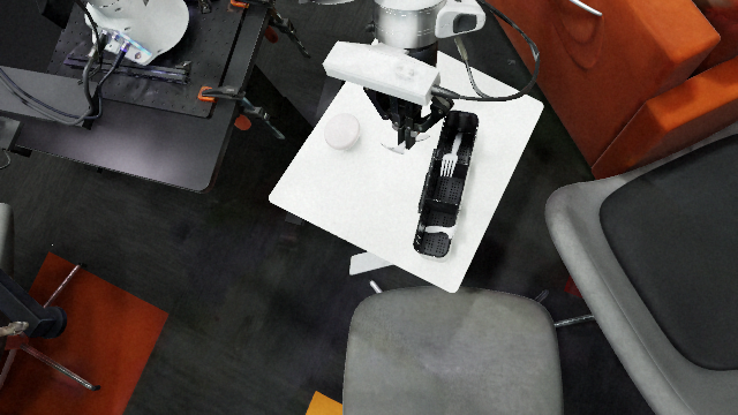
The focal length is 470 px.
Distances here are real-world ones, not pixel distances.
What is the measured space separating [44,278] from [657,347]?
207.3cm

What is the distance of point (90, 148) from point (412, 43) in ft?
2.693

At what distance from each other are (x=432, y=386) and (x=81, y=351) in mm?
1395

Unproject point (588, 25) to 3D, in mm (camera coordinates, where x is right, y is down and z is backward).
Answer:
(462, -382, -993)

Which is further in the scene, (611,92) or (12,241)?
(12,241)

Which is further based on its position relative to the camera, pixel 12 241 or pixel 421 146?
pixel 12 241

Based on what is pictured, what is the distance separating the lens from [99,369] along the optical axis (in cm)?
172.5

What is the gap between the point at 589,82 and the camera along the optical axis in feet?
3.634

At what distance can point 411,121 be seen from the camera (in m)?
0.654

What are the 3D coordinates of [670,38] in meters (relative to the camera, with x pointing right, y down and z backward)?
(0.506, -0.284, -0.792)

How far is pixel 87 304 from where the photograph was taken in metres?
1.793

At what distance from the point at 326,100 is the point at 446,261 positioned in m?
0.964

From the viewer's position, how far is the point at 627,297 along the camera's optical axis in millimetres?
1014

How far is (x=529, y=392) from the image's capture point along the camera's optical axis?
1041mm

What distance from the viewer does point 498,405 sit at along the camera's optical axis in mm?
1047

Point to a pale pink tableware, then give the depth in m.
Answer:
(339, 136), 0.950 m

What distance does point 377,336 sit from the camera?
1146mm

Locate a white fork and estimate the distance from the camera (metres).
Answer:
[453, 155], 0.827 metres
